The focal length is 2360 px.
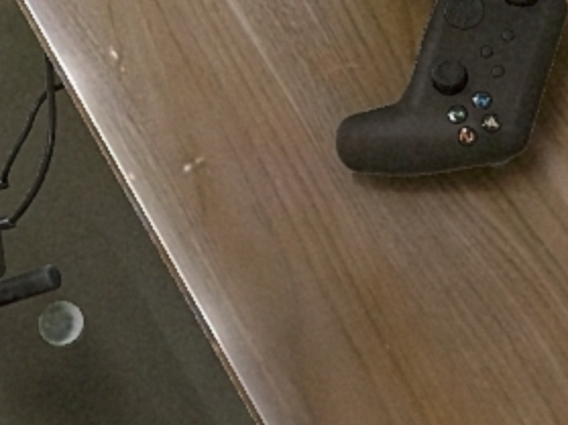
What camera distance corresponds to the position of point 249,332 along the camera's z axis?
133.5 cm

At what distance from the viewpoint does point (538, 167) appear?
1.344 m

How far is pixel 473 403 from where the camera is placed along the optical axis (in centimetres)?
130.8

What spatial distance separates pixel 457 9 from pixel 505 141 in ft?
0.265

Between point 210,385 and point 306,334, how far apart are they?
2.966ft

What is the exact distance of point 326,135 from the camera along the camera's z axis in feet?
4.475

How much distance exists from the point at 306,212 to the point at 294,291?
4.7 centimetres

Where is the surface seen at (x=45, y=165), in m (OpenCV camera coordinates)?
(-0.189, -0.037, 1.883)

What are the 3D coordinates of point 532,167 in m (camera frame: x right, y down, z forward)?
(0.141, -0.026, 1.344)

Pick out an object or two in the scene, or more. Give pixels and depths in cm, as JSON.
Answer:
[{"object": "black game controller", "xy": [512, 21], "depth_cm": 132.5}]

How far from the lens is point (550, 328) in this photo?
4.315ft

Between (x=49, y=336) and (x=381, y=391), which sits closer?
(x=381, y=391)

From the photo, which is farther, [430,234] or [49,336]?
[49,336]

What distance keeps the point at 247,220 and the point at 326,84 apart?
9.3cm

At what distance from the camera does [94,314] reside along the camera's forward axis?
226.0 centimetres

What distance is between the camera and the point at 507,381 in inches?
51.54

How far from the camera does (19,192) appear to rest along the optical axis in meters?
2.305
